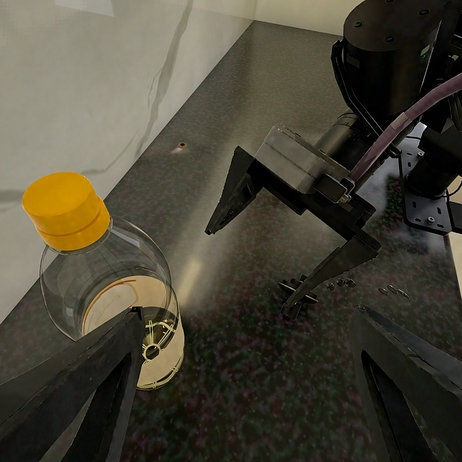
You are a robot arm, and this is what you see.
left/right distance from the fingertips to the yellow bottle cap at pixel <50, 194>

Left: 8.6 cm

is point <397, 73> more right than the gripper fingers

Yes

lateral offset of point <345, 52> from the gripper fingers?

Right: 6.9 cm

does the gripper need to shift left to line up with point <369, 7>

No

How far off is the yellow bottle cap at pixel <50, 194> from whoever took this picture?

12.7 cm

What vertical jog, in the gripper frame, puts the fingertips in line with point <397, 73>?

Up: 7.8 cm

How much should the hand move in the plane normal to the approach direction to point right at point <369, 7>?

Right: 8.3 cm, then up: 11.8 cm

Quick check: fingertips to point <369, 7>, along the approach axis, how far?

16.5 cm

